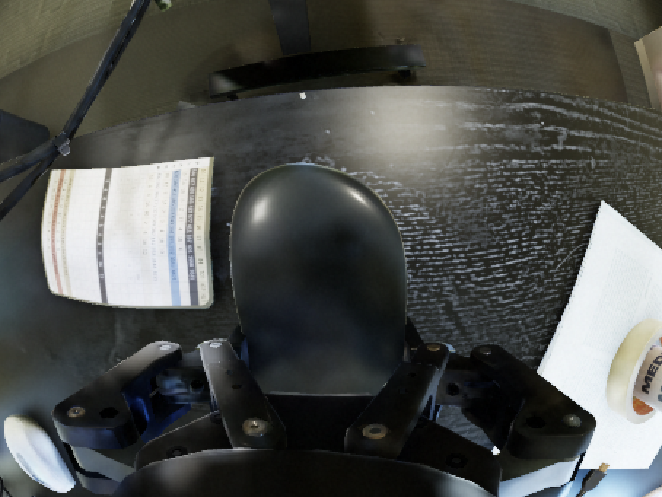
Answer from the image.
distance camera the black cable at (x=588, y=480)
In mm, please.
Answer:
216 millimetres
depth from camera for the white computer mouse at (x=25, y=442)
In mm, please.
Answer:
191 millimetres
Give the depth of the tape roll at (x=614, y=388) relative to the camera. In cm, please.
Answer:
20.1 centimetres
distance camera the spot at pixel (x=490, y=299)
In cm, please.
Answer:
21.2 centimetres
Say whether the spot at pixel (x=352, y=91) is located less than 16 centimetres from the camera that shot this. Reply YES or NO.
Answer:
NO
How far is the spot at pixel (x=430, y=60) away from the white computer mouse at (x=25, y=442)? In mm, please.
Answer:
1199 millimetres
